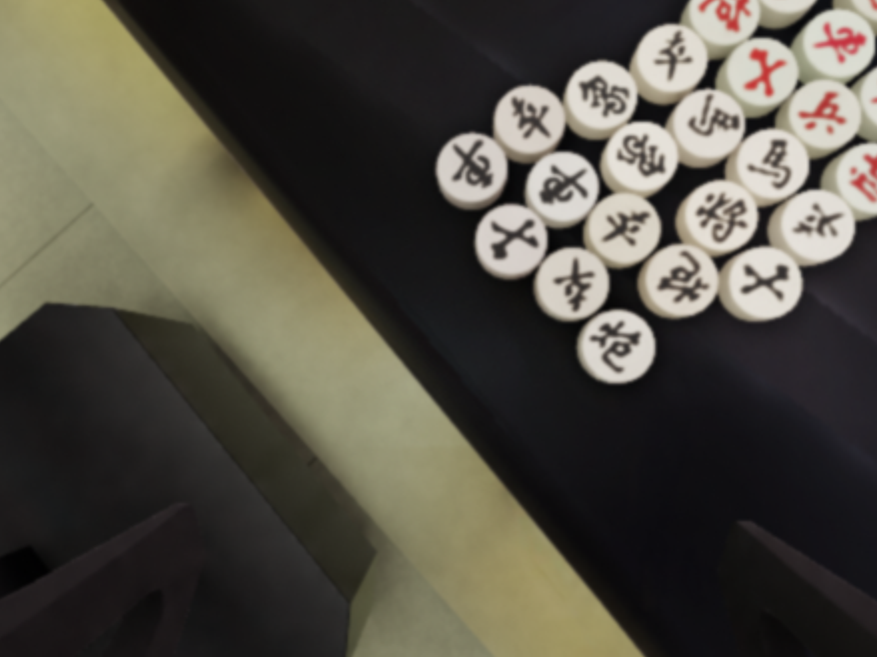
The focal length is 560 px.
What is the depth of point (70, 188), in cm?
99.0
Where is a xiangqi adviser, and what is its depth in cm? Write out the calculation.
Position in the image: (770, 290)
Endpoints: (760, 248), (760, 321)
Apparent size = 321 - 248 = 73 px
True size ≈ 2.6 cm
Distance = focal length · true size / apparent size = 560 · 2.6 / 73 = 19.9 cm
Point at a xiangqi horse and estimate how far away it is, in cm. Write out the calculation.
Position in the image: (770, 160)
Endpoints: (743, 141), (795, 193)
Apparent size = √((795 - 743)² + (193 - 141)²) = 74 px
True size ≈ 2.7 cm
Distance = focal length · true size / apparent size = 560 · 2.7 / 74 = 20.4 cm
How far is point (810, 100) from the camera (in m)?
0.205
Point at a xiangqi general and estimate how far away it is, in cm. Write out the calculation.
Position in the image: (714, 204)
Endpoints: (691, 192), (742, 244)
Apparent size = √((742 - 691)² + (244 - 192)²) = 73 px
True size ≈ 2.6 cm
Distance = focal length · true size / apparent size = 560 · 2.6 / 73 = 19.9 cm
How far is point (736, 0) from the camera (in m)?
0.208
